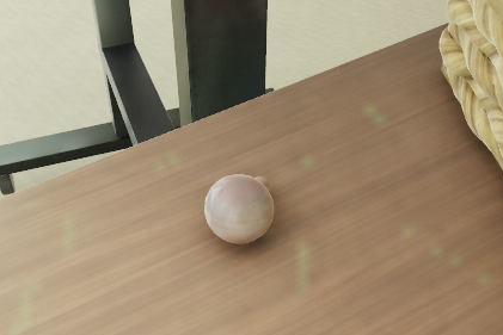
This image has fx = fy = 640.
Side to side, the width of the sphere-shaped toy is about 34 millimeters.
